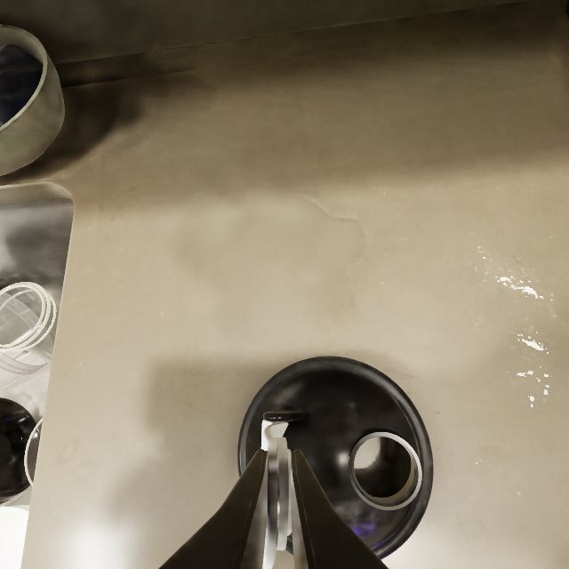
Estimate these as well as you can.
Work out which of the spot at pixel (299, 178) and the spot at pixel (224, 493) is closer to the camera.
The spot at pixel (224, 493).

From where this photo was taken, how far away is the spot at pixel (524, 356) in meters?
0.218 meters.

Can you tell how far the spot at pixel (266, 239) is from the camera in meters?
0.260 meters.

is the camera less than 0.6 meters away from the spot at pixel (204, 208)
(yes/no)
Yes.

